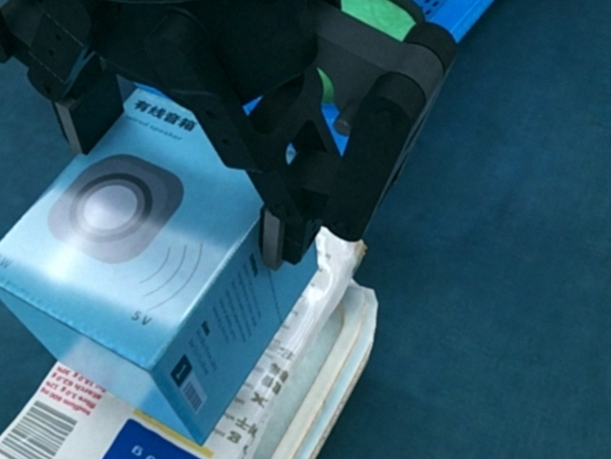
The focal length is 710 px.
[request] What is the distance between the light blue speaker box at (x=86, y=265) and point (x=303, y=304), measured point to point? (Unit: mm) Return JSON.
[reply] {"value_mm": 115}
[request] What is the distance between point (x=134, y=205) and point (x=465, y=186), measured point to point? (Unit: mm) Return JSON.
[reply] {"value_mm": 310}
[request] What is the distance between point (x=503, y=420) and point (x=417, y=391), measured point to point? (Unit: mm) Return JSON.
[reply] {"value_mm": 49}
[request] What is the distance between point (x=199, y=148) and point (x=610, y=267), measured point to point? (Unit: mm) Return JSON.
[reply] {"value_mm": 312}
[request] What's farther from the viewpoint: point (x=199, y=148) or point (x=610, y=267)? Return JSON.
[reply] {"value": "point (x=610, y=267)"}
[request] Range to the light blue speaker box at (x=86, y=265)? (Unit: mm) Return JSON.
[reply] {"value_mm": 214}
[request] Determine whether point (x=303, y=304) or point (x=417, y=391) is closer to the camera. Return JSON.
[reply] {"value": "point (x=303, y=304)"}
